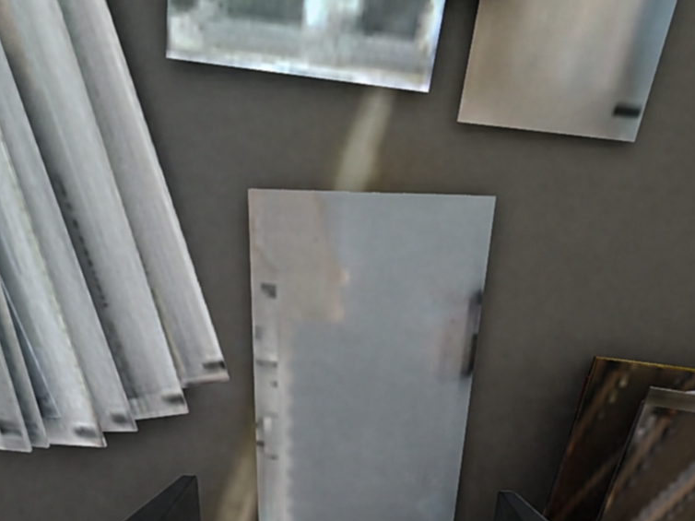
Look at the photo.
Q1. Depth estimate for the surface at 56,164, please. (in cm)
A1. 9.4

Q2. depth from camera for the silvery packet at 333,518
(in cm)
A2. 12.7

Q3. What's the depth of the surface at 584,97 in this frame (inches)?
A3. 3.7

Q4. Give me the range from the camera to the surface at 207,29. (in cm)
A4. 9.0

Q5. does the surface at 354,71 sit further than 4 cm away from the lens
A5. yes

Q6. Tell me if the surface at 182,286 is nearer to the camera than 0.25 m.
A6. yes

